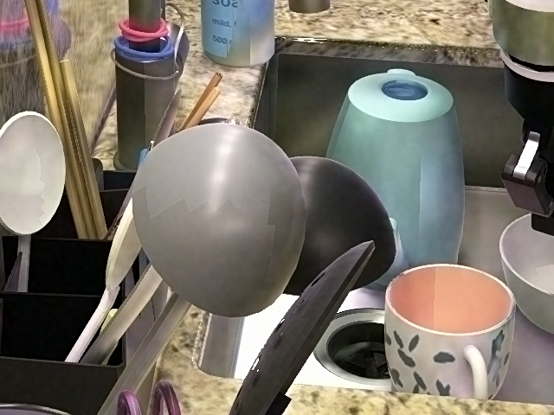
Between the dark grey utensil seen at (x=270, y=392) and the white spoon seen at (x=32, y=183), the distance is 37 cm.
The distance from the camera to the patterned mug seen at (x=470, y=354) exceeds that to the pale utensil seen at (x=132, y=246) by 28 cm.
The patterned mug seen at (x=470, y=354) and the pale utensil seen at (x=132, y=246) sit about 36 cm from each other.
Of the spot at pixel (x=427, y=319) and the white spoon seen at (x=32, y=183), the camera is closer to the white spoon seen at (x=32, y=183).
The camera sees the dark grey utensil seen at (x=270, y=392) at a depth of 43 cm.
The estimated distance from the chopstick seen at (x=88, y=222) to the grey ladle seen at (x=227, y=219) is 31 cm.
